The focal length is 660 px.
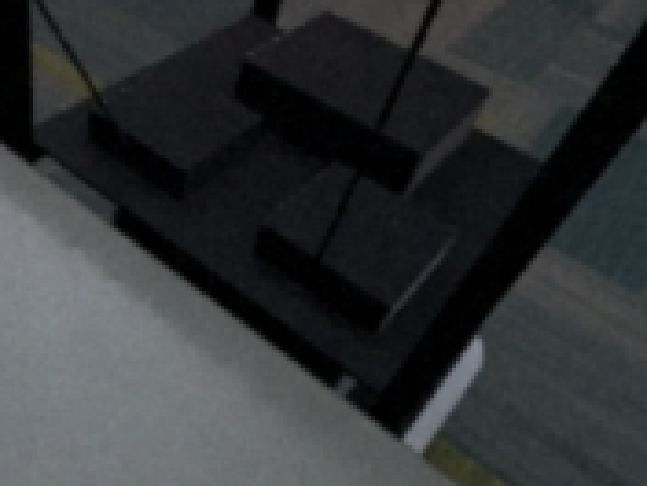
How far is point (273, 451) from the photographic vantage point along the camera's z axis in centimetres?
24.7

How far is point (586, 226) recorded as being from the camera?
172.9cm

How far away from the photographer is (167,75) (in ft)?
2.135

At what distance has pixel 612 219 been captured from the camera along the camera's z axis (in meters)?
1.777

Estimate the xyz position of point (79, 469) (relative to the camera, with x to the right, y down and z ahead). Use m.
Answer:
(-0.086, 0.079, 0.215)

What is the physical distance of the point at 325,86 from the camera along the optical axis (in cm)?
66.1

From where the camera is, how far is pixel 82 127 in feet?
2.029

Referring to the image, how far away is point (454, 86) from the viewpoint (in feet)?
2.362

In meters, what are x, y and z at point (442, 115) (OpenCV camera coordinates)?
(0.094, -0.117, 0.676)

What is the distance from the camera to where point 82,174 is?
573 millimetres

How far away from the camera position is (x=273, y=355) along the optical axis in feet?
0.906
